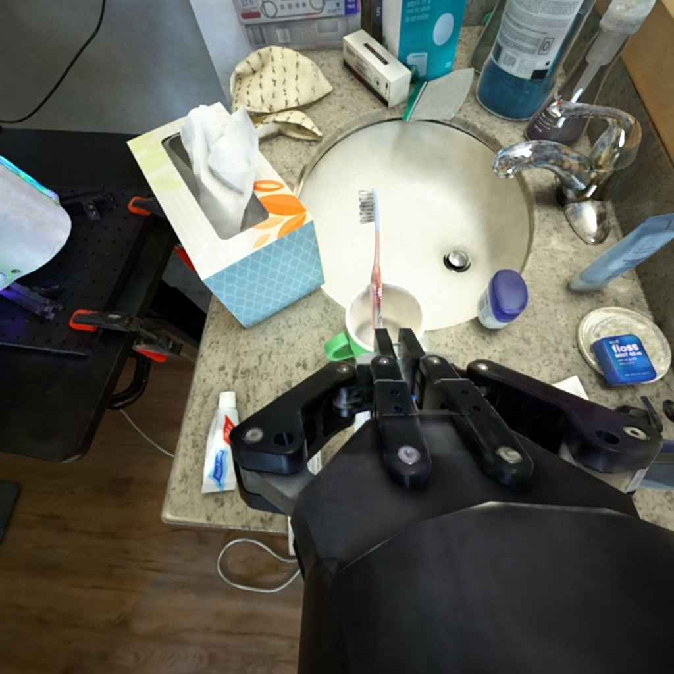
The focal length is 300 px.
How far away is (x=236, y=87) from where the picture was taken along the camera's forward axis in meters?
0.505

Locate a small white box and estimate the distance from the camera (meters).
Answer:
(375, 65), 0.497 meters

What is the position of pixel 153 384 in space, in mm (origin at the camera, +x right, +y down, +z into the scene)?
(-785, 201, 1262)

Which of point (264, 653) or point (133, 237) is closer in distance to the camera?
point (133, 237)

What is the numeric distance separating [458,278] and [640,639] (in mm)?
574

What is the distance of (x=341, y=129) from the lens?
51.3 cm

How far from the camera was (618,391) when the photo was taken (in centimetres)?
32.5

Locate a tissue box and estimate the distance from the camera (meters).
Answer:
[251,262], 0.288 meters

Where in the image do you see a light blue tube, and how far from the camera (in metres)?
[608,264], 0.314 metres

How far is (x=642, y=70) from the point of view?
0.374m

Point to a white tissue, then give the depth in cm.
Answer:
(233, 180), 30.0 cm

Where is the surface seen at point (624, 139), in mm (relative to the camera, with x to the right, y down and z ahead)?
(321, -220, 331)

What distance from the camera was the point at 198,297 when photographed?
1.390 m

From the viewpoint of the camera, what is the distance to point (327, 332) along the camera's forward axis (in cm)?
37.2

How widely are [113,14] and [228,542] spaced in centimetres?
155.9

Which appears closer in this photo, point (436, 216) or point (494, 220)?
point (494, 220)

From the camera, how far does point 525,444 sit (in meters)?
0.087

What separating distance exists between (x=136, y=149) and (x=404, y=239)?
17.04 inches

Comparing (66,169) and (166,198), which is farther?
(66,169)

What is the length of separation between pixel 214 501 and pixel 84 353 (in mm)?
302

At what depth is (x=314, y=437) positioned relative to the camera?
11.3 cm

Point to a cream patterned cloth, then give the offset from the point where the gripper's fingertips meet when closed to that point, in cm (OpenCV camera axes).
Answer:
[266,91], offset (-14.7, -39.9, 30.3)
